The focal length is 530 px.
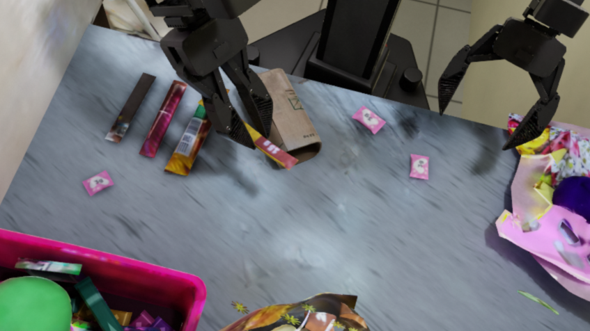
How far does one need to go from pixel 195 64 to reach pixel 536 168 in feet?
1.810

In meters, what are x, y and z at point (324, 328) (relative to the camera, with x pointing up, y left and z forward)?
(-0.158, -0.028, 0.506)

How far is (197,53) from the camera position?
0.579 metres

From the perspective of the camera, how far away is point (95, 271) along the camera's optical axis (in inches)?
25.20

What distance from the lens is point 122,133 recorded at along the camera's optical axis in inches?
30.68

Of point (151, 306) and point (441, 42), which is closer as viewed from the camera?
point (151, 306)

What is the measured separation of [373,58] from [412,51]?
1.049 feet

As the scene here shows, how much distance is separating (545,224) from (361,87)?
0.641 metres

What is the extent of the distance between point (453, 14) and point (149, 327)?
170.4 cm

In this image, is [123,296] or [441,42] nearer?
[123,296]

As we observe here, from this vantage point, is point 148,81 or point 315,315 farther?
point 148,81

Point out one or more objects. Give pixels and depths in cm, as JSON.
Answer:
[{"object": "magenta snack packet", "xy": [171, 94], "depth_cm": 81.3}, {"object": "green ball", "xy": [47, 314], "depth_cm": 58.4}, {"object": "long yellow snack pack", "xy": [265, 149], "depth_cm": 67.1}, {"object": "pink paper", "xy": [565, 257], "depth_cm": 71.6}]

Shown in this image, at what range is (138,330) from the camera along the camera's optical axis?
0.633m

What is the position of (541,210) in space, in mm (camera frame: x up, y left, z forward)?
(-66, -363, 764)

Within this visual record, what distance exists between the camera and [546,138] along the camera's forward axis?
821mm

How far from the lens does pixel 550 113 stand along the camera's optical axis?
26.43 inches

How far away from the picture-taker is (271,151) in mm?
669

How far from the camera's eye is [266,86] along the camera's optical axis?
0.785m
